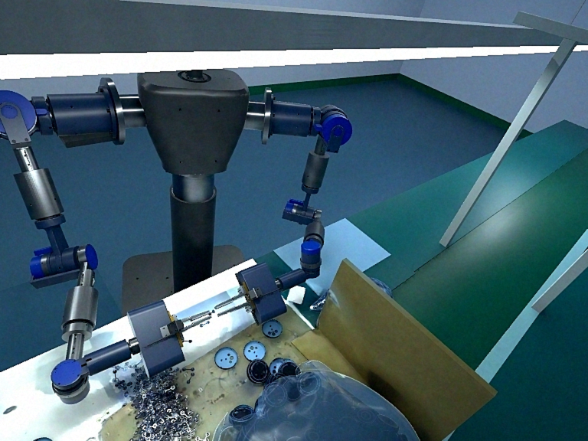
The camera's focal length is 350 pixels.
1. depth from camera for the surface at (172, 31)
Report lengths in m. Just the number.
0.425
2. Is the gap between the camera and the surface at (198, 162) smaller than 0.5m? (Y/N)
N
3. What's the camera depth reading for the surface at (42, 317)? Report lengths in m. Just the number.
1.796
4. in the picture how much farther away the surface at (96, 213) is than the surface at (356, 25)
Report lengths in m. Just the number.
1.819
